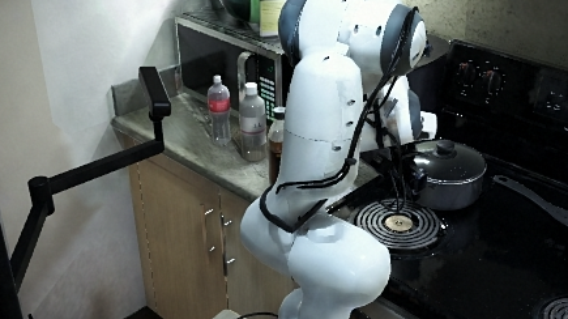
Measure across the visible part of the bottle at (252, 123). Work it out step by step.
Real size: about 22.1 cm
Endpoints: (252, 82), (252, 161)
Size in the image = 161 - 82 = 79 px
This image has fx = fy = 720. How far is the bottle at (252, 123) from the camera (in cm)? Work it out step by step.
Distance = focal length * real size / size in the image = 720 * 22.1 / 79 = 201.4 cm
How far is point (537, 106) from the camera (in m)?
1.72
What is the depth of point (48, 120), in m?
2.05
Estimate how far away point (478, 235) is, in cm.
157.5
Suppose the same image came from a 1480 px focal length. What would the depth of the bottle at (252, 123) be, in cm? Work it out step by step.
Distance = focal length * real size / size in the image = 1480 * 22.1 / 79 = 414.0 cm
